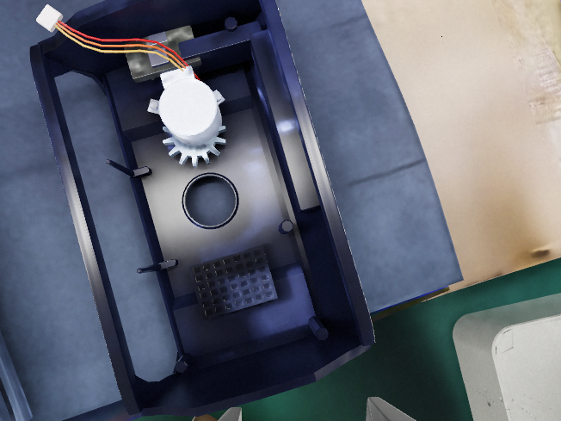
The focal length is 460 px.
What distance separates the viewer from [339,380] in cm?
110.6

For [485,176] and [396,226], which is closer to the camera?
[396,226]

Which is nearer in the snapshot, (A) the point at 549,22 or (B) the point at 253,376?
(B) the point at 253,376

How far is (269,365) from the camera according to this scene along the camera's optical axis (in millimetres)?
218

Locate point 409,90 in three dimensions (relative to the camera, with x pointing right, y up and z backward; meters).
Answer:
(0.116, 0.108, -0.420)

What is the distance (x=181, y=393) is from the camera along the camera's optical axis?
0.703 feet

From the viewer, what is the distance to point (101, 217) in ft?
0.876

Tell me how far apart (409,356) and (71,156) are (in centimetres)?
106.5

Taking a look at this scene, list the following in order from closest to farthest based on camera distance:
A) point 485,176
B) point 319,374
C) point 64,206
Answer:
point 319,374
point 64,206
point 485,176

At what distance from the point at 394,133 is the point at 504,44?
0.229m

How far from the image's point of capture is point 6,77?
27.1 centimetres

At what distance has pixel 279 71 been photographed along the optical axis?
230 mm

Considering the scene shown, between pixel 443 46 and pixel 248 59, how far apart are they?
0.248 meters

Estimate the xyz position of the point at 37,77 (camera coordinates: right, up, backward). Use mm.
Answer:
(-113, 62, -212)

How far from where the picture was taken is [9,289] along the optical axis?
0.262 m

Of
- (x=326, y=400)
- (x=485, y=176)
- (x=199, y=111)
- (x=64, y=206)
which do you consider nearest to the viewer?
(x=199, y=111)

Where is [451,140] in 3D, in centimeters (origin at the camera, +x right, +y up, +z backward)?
(15.3, 6.2, -41.6)

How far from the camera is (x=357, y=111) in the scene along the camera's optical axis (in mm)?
277

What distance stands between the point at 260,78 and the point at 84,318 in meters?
0.169

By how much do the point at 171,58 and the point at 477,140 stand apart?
0.297m

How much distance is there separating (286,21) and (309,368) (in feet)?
0.658

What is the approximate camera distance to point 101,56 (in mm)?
236

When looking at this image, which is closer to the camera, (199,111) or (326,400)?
(199,111)
